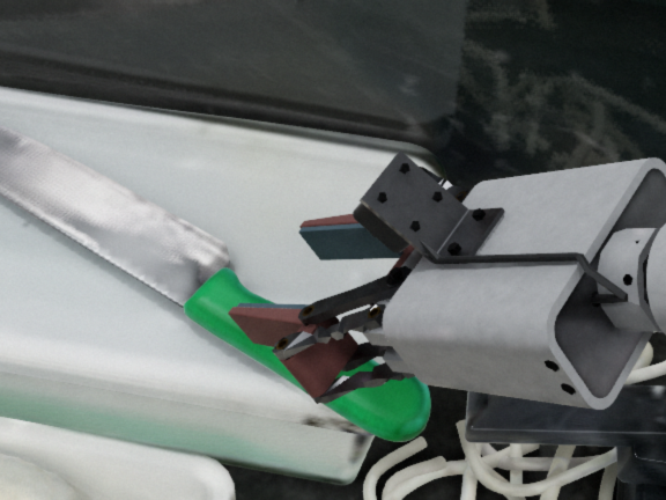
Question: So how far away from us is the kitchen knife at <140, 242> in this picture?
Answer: 58.2 cm.

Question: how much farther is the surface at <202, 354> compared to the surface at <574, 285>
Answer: 21.9 cm.

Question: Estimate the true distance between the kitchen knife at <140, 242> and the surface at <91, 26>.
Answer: 13.5 cm.

